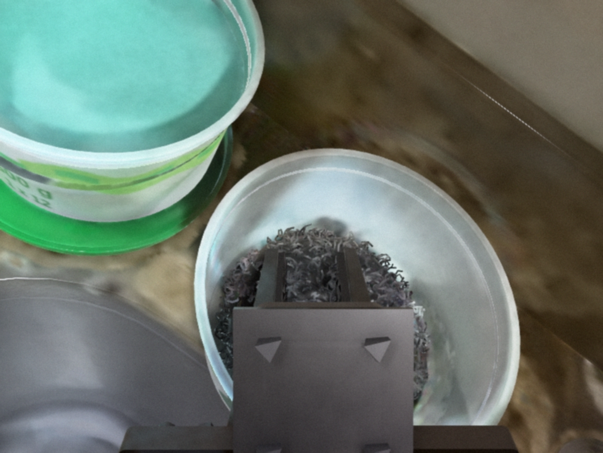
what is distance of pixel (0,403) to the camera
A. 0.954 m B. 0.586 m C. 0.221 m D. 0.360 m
D
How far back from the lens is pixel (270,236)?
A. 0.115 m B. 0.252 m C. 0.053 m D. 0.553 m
B
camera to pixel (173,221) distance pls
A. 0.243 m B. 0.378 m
A
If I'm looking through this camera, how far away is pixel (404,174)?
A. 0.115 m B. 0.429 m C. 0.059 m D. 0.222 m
D
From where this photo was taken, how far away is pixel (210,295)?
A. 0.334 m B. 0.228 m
B
